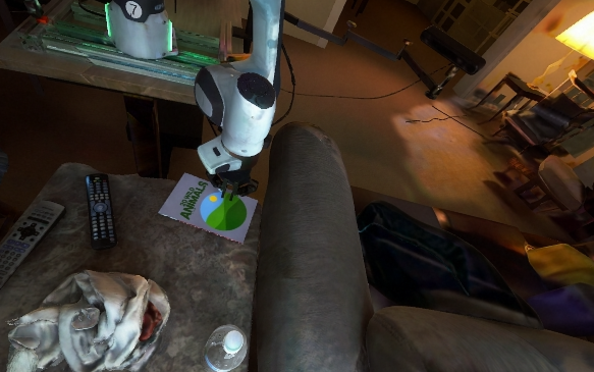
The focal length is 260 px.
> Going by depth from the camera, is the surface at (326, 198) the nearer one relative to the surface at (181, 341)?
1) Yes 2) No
2)
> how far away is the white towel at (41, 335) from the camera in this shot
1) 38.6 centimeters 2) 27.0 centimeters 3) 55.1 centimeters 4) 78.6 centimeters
1)
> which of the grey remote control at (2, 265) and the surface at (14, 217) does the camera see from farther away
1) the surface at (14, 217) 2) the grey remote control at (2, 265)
1)
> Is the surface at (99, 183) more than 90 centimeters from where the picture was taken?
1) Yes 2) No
2)
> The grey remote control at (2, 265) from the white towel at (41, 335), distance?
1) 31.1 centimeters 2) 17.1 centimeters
2)
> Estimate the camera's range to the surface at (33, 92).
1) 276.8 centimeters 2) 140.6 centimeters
2)
